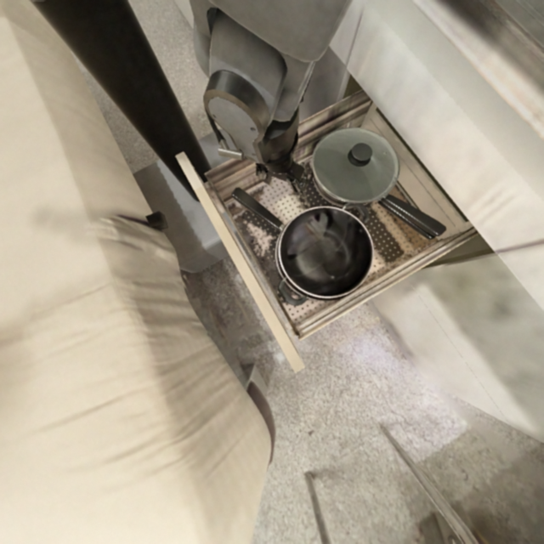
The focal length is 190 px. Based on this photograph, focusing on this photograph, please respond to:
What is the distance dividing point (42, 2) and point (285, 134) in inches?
15.63

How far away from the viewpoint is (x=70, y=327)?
0.34 meters

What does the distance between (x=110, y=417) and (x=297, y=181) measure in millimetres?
527

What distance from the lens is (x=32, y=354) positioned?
1.111ft

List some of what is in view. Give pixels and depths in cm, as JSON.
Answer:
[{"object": "glass pot lid", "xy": [350, 153], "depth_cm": 45.8}, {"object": "black pan", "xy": [311, 247], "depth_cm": 51.2}]

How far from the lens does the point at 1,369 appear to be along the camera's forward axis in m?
0.34

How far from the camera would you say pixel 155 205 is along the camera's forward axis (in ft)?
2.57

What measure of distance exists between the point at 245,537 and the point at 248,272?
43.3 cm

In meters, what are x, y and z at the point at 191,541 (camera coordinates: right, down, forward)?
(-0.123, 0.413, 0.286)

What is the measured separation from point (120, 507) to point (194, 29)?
1.988 ft

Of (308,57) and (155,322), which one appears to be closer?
(308,57)

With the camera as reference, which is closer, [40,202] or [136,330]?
[136,330]

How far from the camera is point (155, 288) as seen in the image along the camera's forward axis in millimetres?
420

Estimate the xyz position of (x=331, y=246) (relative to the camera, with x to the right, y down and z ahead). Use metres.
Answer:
(0.161, -0.071, 0.511)

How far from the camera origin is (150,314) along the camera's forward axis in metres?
0.38

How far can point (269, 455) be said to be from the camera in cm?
45.4

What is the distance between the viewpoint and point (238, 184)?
0.49 meters

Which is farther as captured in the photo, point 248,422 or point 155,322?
point 248,422
